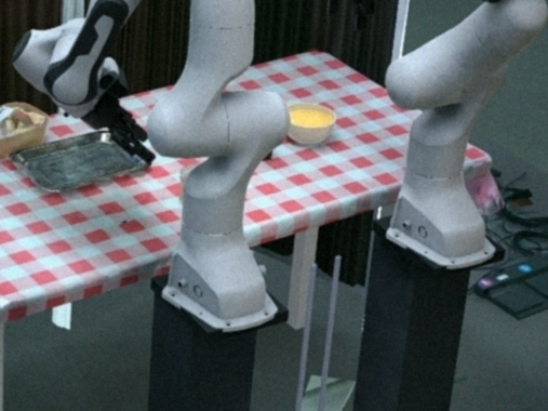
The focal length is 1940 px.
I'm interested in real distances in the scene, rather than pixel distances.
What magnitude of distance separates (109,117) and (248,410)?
0.61 meters

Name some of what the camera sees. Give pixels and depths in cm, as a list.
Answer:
- metal tray (87, 155): 397.8 cm
- bowl (295, 131): 406.5 cm

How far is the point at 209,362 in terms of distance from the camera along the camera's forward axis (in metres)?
3.55

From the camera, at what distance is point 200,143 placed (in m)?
3.33

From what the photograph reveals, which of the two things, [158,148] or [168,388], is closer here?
[158,148]

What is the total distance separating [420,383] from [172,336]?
604 millimetres

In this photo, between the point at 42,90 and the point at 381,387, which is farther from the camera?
the point at 381,387

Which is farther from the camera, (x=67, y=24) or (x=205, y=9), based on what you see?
(x=67, y=24)

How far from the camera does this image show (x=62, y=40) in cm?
355.5

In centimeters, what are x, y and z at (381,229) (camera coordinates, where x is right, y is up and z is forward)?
(20.9, -4.7, 378.6)

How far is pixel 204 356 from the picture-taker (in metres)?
3.53

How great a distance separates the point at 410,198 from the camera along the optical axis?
12.204 feet

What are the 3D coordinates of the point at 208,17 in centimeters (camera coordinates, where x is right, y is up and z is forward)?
(-11.1, 31.5, 326.0)

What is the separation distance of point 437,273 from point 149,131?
0.67m

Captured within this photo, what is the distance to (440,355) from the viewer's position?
153.47 inches

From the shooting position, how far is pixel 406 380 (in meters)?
3.88

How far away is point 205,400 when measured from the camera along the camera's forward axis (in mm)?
3588

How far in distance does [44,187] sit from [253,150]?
2.010 ft
